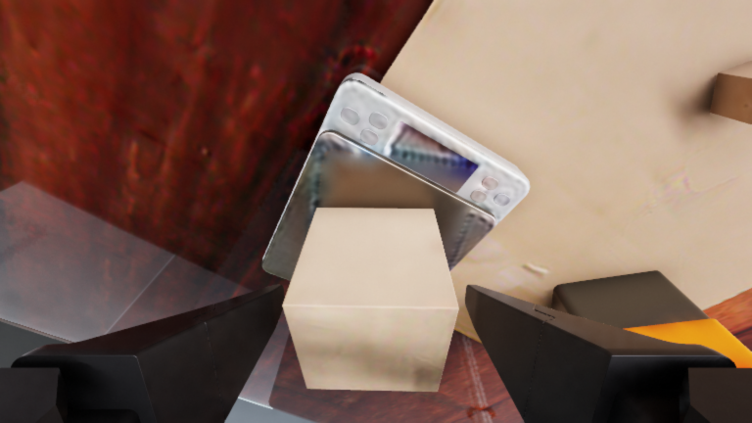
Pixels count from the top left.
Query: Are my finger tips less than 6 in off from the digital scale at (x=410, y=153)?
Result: yep
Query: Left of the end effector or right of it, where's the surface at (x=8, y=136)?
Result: left
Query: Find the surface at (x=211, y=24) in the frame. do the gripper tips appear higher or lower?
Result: lower
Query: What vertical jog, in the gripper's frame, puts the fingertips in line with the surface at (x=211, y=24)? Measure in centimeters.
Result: 11.7 up
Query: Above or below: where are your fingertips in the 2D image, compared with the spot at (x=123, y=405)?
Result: above
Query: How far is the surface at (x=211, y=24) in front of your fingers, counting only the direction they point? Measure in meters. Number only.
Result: 0.022
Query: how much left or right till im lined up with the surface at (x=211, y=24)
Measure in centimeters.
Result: 7.0 to the left
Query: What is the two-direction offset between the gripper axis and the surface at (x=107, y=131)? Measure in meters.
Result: 0.142 to the left, 0.072 up
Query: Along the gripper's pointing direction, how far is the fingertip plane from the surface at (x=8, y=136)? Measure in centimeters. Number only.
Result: 4.1
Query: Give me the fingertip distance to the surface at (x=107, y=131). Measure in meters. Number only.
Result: 0.164
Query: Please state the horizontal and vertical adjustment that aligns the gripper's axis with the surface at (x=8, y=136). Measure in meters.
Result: 0.199 to the left, 0.070 up
